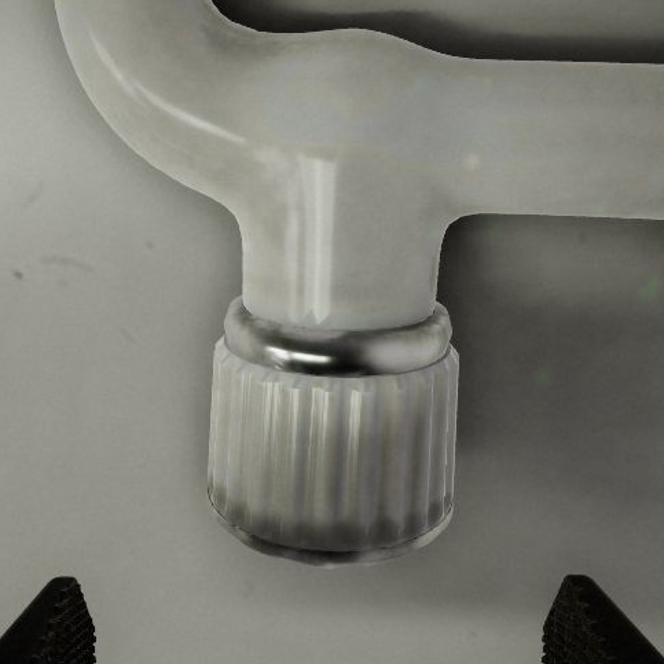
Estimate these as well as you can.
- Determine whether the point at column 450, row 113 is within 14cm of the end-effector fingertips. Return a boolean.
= true
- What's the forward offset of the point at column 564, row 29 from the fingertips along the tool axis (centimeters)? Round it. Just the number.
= 5
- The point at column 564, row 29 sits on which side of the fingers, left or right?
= right
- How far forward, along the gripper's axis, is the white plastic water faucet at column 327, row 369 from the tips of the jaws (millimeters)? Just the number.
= 13
